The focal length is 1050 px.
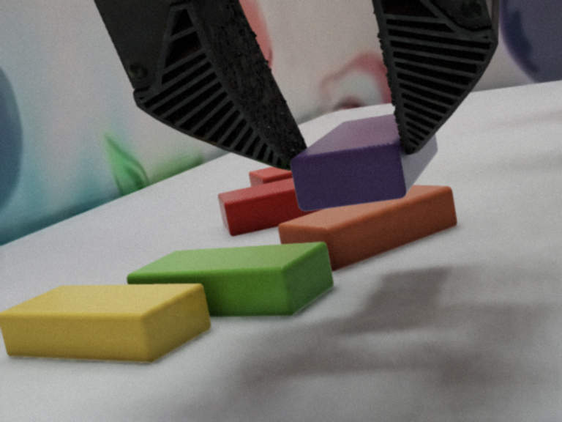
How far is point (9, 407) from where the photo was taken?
283 millimetres

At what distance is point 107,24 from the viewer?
0.254 m

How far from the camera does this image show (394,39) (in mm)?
242

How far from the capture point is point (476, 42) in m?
0.242

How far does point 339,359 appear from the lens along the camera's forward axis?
0.271 metres

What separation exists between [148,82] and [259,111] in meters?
0.030

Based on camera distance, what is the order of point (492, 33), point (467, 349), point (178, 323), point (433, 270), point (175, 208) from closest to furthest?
point (492, 33)
point (467, 349)
point (178, 323)
point (433, 270)
point (175, 208)

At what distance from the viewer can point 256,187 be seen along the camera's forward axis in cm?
47.2

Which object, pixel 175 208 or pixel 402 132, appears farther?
pixel 175 208

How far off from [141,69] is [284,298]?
3.51 inches

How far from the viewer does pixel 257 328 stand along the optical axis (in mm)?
311

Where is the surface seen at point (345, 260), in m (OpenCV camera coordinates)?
(0.022, 0.017, 0.360)

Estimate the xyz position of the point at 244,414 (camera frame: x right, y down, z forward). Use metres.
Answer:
(-0.008, 0.047, 0.246)

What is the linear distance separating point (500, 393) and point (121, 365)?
0.385ft

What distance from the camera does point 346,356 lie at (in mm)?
272

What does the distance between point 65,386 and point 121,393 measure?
23 mm

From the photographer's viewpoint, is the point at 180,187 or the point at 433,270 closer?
the point at 433,270
